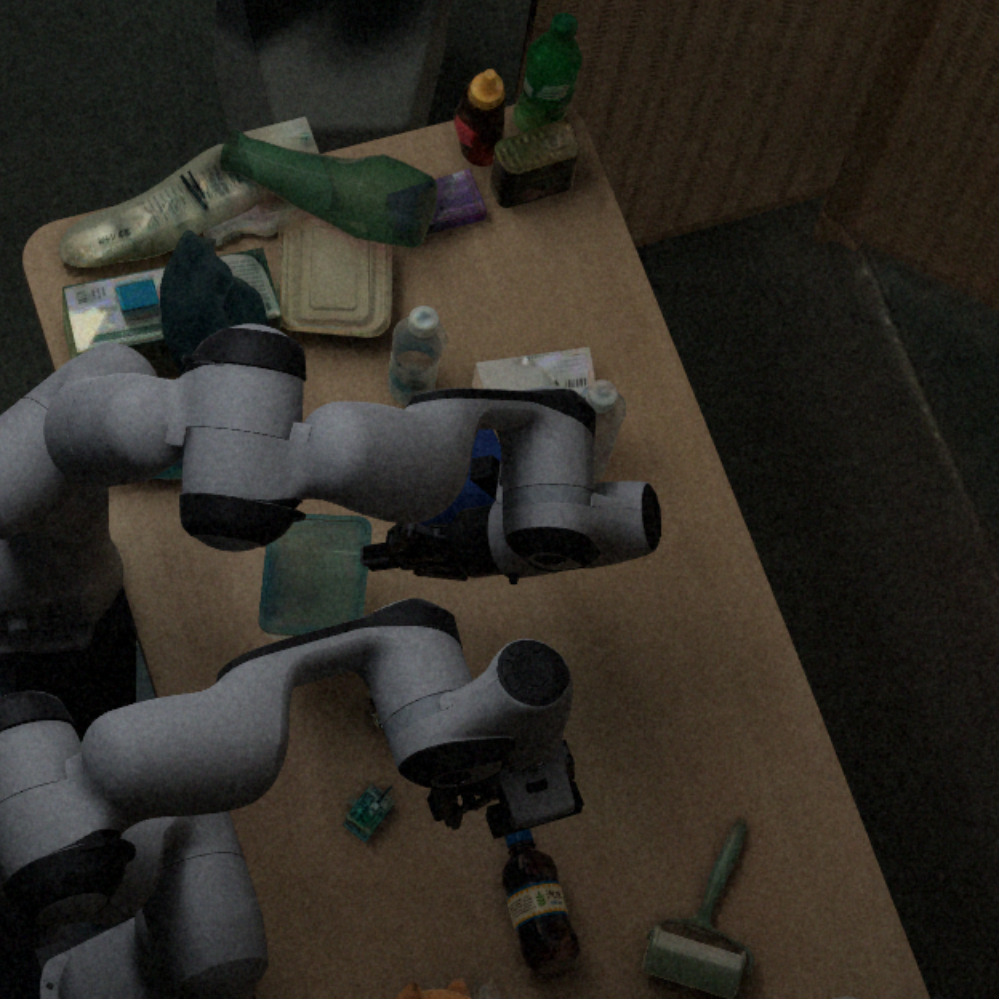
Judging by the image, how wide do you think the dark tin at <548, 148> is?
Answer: 0.4 ft
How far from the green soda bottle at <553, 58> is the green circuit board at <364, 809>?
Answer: 3.0 ft
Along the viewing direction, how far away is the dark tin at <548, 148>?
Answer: 14.7 ft
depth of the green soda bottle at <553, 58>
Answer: 14.6 ft
